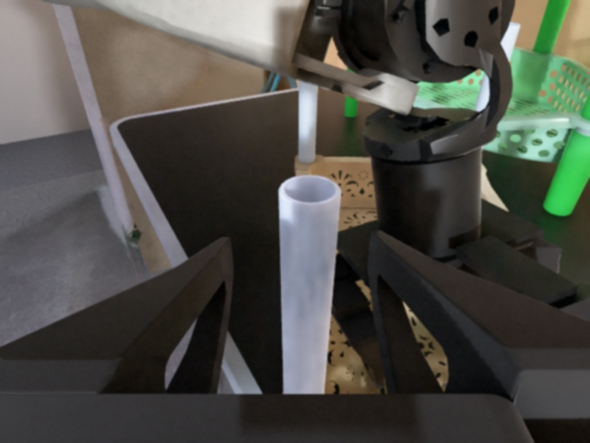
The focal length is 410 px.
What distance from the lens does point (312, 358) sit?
15.3cm

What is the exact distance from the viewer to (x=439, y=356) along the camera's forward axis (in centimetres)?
29.5

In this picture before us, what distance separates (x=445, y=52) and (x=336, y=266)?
0.140 meters

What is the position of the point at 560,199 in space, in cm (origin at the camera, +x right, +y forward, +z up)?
(28.7, 44.1, 2.3)

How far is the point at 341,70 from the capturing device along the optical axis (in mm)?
186

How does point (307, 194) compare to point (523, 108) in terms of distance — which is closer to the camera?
point (307, 194)

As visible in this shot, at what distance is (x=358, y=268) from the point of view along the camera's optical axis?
0.730 ft

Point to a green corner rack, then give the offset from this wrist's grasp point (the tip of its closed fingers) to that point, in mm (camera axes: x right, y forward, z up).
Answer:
(537, 77), offset (363, 483, 226)

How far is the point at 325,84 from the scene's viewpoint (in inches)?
7.57

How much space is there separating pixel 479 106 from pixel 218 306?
0.369 m

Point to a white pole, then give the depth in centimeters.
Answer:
(313, 280), 13.1 centimeters

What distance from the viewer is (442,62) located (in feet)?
0.547

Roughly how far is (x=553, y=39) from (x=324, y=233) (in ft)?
2.148

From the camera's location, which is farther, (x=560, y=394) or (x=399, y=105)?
(x=399, y=105)

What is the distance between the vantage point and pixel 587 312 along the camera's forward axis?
6.06 inches

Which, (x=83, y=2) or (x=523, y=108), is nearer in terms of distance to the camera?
(x=83, y=2)

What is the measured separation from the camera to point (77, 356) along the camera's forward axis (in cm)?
5.4

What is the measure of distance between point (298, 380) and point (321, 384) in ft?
0.039

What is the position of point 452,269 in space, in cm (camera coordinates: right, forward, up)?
(3.2, 8.3, -1.0)
